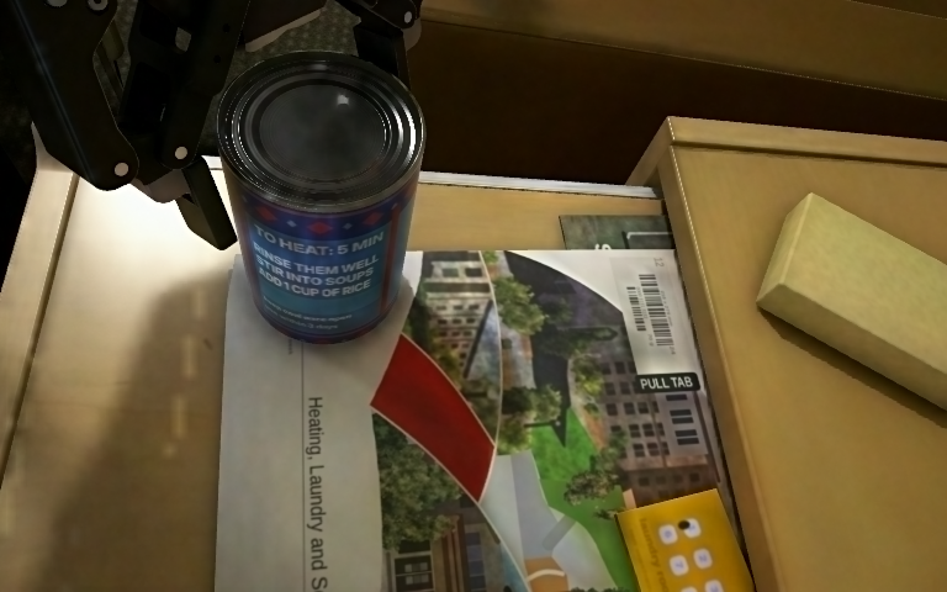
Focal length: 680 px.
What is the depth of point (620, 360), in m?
0.347
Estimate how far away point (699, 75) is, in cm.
49.4
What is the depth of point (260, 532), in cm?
28.0
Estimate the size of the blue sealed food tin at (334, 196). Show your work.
Physical span: about 12.6 cm
Opposite edges: (301, 50), (366, 333)
Span in pixels = sqrt((366 - 301)^2 + (333 - 50)^2) = 290 px
